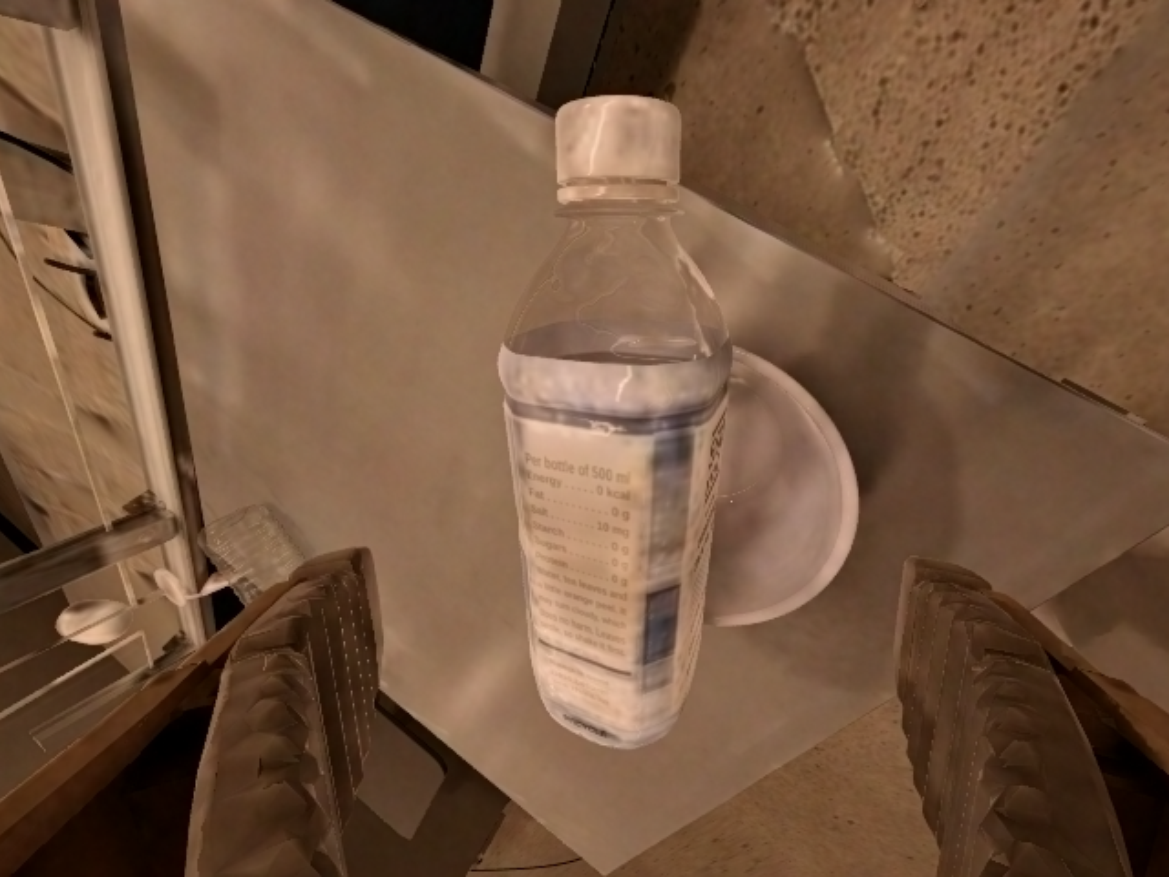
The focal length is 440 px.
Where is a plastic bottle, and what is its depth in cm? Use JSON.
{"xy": [581, 457], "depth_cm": 11.2}
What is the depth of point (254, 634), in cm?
6.1
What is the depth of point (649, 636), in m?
0.13
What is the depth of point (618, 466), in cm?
10.9
